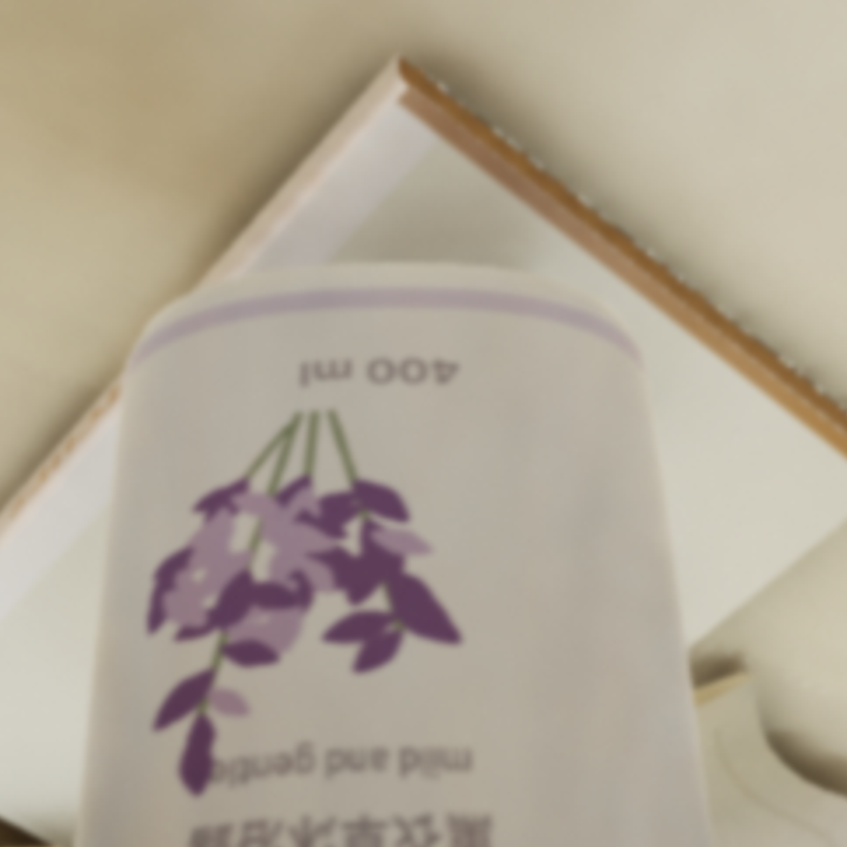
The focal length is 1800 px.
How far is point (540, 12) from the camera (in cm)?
26.9
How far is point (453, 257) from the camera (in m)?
0.28
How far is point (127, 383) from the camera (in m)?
0.24
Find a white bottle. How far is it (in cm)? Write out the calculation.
Position in the image: (348, 803)
Endpoints: (84, 761), (703, 761)
Span in pixels = 703 − 84 = 619 px
Actual span ≈ 6.7 cm
Distance from the camera = focal length × actual span ÷ span in pixels = 1800 × 6.7 ÷ 619 = 19.5 cm
